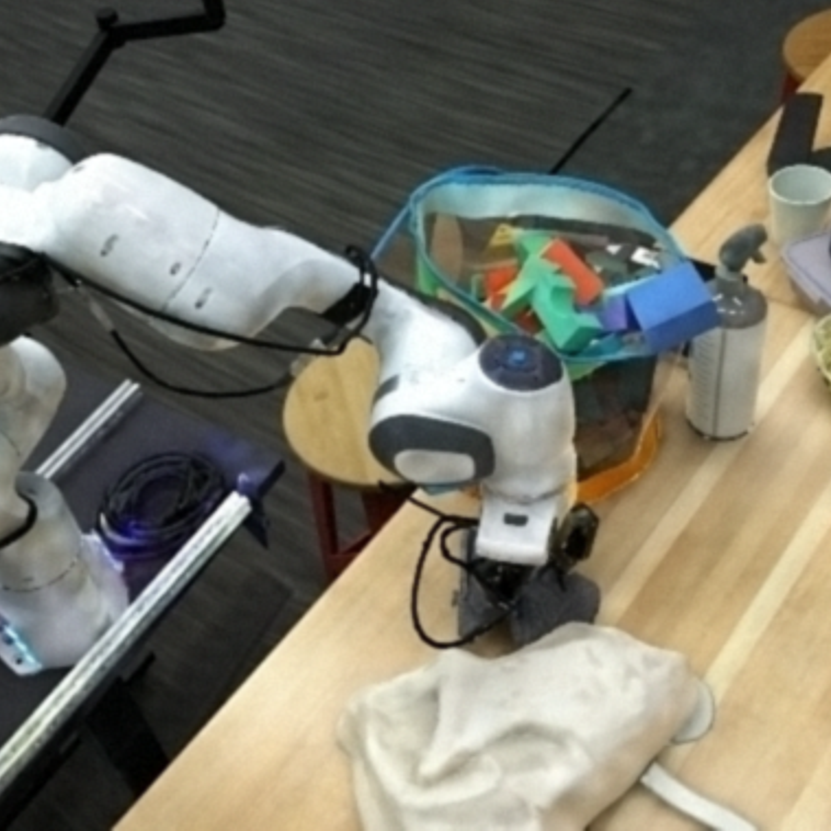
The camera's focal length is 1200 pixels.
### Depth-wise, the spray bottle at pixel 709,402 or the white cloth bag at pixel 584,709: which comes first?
the white cloth bag

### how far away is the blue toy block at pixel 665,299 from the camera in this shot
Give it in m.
about 1.20 metres

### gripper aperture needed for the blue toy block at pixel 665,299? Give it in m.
about 0.07 metres

